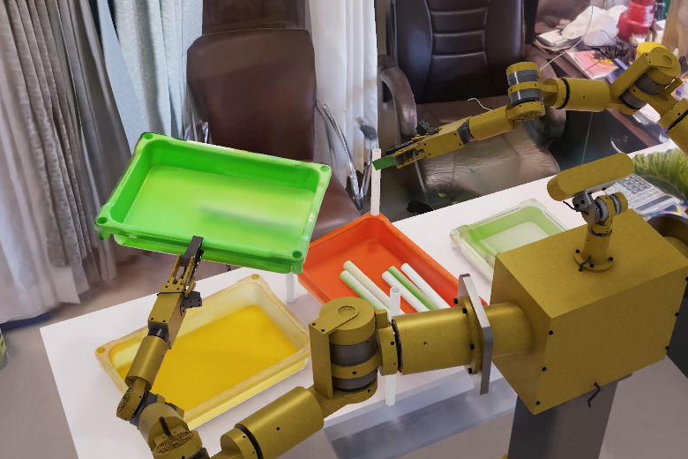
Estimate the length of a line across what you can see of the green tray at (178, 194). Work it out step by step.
Actual span ≈ 44.3 cm
Opposite edges: (116, 185), (315, 222)
Span in the image = √((315 - 116)² + (222 - 185)²) = 202 px
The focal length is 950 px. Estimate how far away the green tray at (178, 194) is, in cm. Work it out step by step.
Depth = focal length · actual span / span in the image = 950 · 44.3 / 202 = 208.3 cm
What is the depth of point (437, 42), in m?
3.50
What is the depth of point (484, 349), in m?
1.57
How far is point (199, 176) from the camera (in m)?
2.19
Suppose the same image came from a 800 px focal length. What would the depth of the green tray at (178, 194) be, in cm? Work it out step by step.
Depth = focal length · actual span / span in the image = 800 · 44.3 / 202 = 175.4 cm
